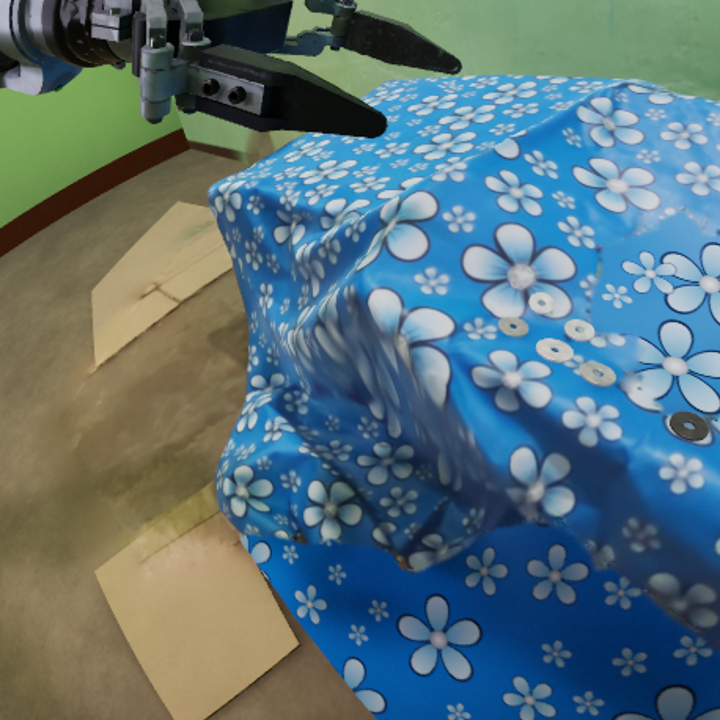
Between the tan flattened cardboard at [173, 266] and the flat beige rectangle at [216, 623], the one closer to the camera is the flat beige rectangle.
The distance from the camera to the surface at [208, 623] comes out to forty centimetres.
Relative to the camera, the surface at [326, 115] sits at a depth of twelve centimetres.
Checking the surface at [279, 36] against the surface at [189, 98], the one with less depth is the surface at [189, 98].
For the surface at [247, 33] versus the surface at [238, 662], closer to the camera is the surface at [247, 33].
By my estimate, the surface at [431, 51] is nineteen centimetres from the camera.
